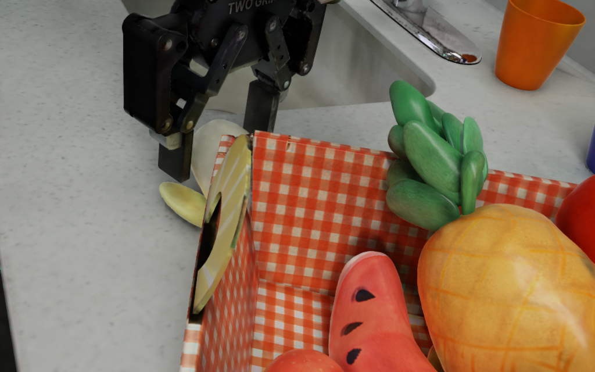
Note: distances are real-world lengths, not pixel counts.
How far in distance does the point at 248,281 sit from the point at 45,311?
112 millimetres

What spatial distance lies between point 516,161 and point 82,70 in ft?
1.237

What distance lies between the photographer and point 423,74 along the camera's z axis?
26.83 inches

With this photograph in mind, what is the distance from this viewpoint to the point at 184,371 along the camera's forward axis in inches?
8.68

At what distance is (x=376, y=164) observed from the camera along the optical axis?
34.9 cm

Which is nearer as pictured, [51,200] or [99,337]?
[99,337]

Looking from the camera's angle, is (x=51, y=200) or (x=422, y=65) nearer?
(x=51, y=200)

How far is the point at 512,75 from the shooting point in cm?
67.7

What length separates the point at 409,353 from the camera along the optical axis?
0.291m

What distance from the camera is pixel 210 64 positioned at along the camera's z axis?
366 mm

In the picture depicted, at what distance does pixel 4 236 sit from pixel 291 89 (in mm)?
573

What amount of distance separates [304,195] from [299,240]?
1.08 inches

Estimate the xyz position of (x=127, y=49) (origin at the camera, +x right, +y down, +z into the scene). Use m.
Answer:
(-0.086, -0.069, 0.336)

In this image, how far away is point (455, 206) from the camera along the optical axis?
0.309 m

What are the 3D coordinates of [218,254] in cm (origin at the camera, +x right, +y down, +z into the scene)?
(-2.9, 2.5, 23.9)

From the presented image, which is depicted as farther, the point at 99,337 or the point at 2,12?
the point at 2,12

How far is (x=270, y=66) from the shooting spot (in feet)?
1.338

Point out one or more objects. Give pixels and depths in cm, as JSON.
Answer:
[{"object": "orange plastic cup", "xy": [534, 34], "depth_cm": 63.9}]
